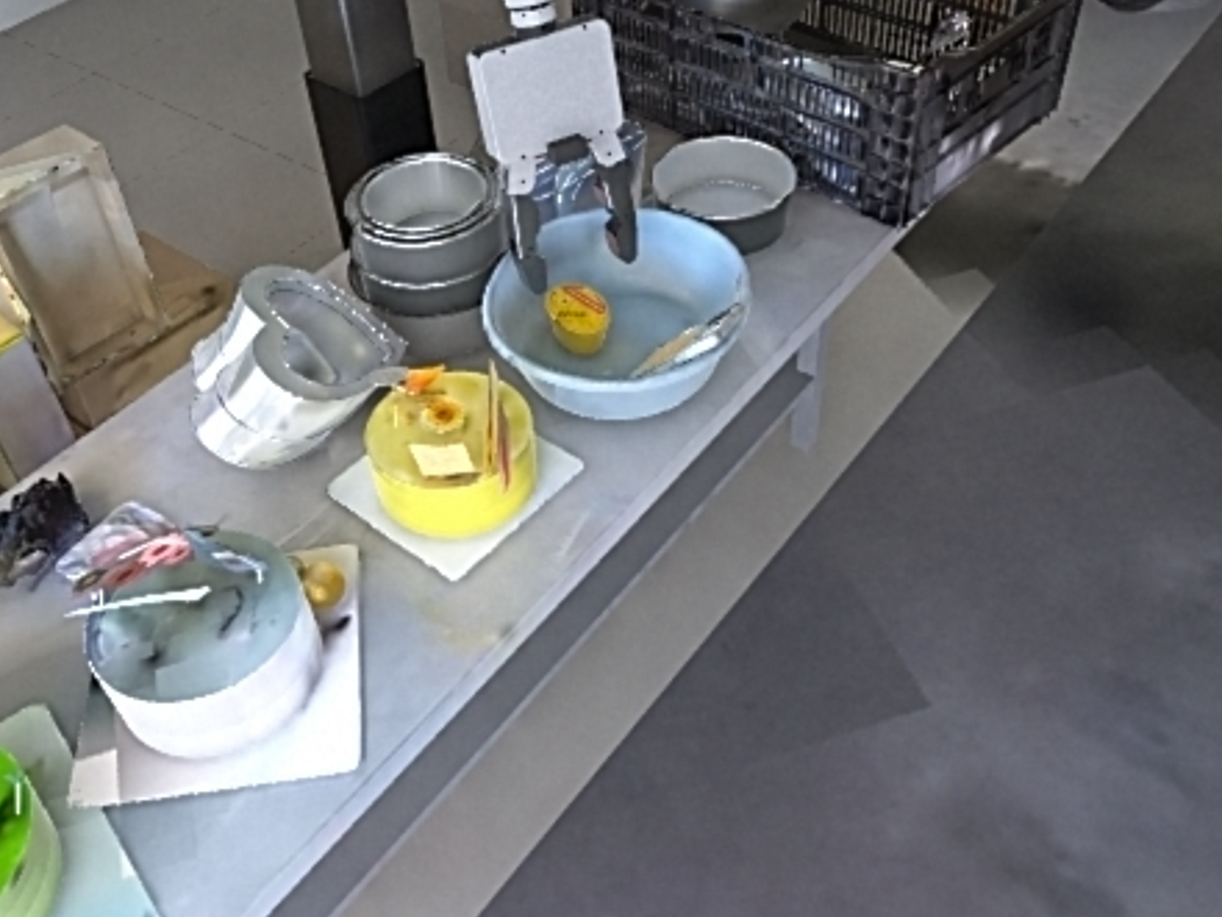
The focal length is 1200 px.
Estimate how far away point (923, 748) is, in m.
1.759
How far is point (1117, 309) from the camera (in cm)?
242.1
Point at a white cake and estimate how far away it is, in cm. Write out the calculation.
Position in the image: (256, 671)
Opposite edges: (91, 666), (357, 666)
Apparent span = 357 − 91 = 266 px
True span ≈ 24.4 cm
Depth = focal length × true span / apparent span = 1200 × 24.4 / 266 = 110.1 cm
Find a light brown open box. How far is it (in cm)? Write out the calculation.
Position in the image: (79, 273)
Opposite edges: (12, 150), (113, 358)
Apparent span = √((113 − 12)² + (358 − 150)²) = 231 px
True span ≈ 38.4 cm
Depth = focal length × true span / apparent span = 1200 × 38.4 / 231 = 199.5 cm
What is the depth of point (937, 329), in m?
2.428
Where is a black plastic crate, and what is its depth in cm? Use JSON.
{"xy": [892, 184], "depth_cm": 155.4}
